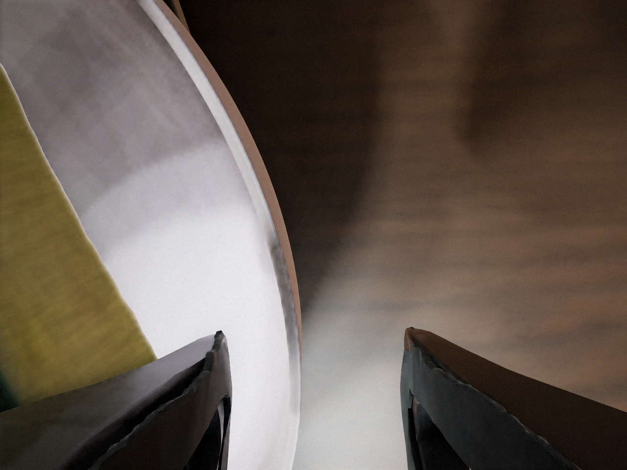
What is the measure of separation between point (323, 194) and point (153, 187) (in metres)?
0.04

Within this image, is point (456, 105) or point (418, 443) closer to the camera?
point (418, 443)

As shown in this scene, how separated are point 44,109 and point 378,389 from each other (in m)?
0.11

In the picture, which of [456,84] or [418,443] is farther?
[456,84]

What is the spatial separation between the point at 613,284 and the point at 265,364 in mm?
83

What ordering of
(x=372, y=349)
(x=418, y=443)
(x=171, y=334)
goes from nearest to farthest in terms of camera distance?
1. (x=418, y=443)
2. (x=171, y=334)
3. (x=372, y=349)

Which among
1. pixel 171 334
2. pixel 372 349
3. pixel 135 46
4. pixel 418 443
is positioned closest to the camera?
pixel 418 443

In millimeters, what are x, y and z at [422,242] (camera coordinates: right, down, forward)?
(26, 2, 143)

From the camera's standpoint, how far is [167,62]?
11.1 cm

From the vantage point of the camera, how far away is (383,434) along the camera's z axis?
165 mm

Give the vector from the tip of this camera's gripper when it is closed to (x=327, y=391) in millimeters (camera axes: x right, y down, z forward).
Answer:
(3, 20, 59)

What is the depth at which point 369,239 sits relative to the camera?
0.476 ft

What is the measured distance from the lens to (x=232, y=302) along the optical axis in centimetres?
12.4

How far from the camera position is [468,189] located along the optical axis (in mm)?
136

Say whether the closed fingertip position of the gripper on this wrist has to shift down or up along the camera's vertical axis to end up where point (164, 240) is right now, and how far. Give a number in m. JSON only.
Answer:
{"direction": "up", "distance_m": 0.022}

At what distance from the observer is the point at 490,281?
143 millimetres

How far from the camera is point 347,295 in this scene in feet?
0.50

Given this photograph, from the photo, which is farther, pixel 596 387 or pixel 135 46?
pixel 596 387

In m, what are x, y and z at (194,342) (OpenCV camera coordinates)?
(-0.018, 0.017, 0.091)

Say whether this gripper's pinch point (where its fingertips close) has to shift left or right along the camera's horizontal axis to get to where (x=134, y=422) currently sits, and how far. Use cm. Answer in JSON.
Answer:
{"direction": "left", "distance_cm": 1.7}

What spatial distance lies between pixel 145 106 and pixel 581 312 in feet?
0.36

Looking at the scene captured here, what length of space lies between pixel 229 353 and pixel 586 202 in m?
0.09

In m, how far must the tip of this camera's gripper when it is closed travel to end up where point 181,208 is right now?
0.04

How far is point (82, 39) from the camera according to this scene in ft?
0.38

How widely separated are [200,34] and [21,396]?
0.09m

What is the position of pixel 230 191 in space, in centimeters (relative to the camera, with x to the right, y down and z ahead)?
(-1.6, -0.8, 11.6)

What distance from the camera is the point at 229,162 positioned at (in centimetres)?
11.4
